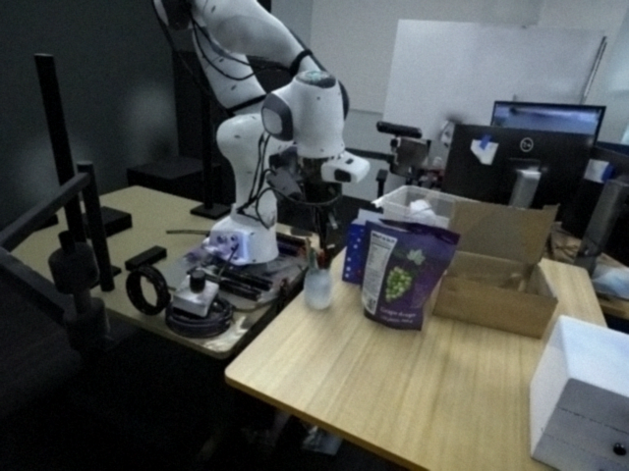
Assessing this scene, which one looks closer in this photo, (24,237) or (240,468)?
(24,237)

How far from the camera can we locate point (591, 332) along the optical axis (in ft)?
1.99

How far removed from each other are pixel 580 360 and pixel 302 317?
0.50 meters

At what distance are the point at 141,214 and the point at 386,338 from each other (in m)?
1.03

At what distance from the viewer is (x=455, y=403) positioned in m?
0.66

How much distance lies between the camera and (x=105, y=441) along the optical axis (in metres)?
1.46

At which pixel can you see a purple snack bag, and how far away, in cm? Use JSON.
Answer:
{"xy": [392, 304], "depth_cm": 81.7}

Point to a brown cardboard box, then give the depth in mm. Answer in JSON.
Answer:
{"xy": [502, 272], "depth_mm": 966}

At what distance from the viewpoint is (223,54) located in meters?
0.83

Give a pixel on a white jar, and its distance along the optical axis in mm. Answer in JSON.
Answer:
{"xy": [316, 295], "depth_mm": 854}

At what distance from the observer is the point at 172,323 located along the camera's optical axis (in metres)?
0.85

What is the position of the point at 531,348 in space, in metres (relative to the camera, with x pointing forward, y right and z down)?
(0.813, 0.455, 0.238)

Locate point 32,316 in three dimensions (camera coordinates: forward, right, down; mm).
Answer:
(2057, -1497, 431)

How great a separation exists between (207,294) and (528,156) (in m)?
1.19

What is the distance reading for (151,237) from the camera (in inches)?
49.28

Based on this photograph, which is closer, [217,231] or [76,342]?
[76,342]

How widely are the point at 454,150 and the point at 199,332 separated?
103.4 centimetres

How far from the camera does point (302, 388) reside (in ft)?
2.18

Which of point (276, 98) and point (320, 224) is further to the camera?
point (320, 224)

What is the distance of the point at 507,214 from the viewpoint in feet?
3.00
